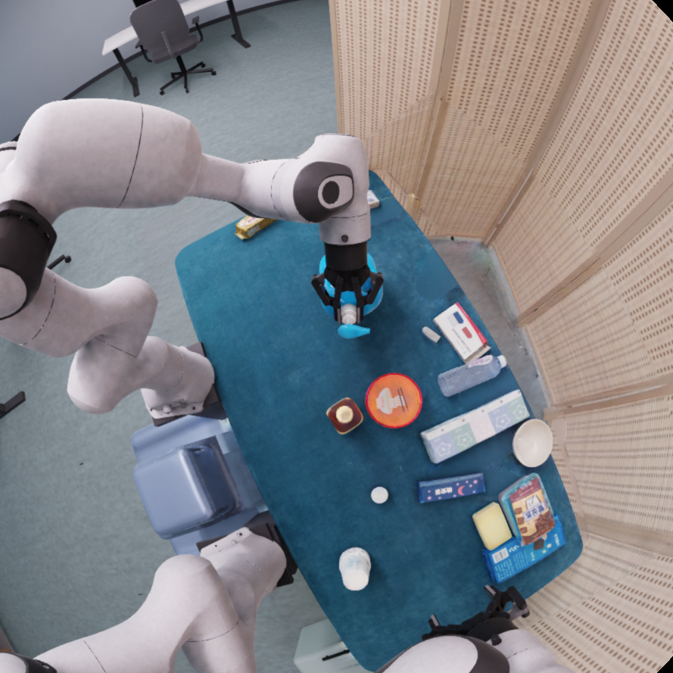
d(the yellow sponge near (484, 521), the point at (1, 240)) (metres) = 0.956
estimated depth of the point at (394, 644) (metres) = 0.586
Euclidean the point at (502, 432)–the point at (369, 443) (metres) = 0.349
the yellow sponge near (484, 521)-the point at (200, 565) closer to camera = point at (200, 565)
distance from camera to the point at (331, 574) (metres) = 0.660
